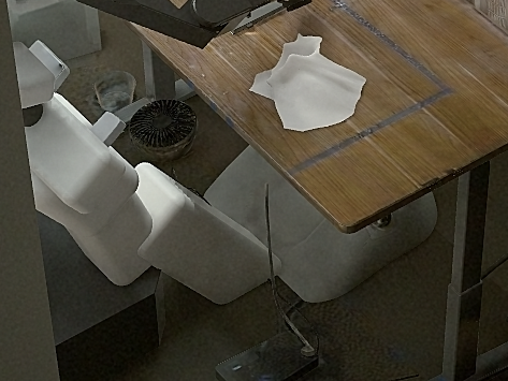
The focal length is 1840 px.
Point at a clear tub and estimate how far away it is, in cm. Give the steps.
Location: (120, 94)
Endpoints: (97, 97), (135, 81)
Apparent size = √((135 − 97)² + (97 − 81)²) = 41 px
Real size ≈ 12.9 cm
Depth = focal length × real size / apparent size = 1840 × 12.9 / 41 = 578.9 cm
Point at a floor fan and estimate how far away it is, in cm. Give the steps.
Location: (154, 119)
Endpoints: (128, 130), (197, 130)
Apparent size = 197 − 128 = 69 px
Real size ≈ 21.2 cm
Depth = focal length × real size / apparent size = 1840 × 21.2 / 69 = 565.3 cm
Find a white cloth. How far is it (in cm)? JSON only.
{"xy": [304, 97], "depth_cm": 440.6}
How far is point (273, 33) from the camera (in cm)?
463.1
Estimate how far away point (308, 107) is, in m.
4.396
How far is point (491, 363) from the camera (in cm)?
492.5
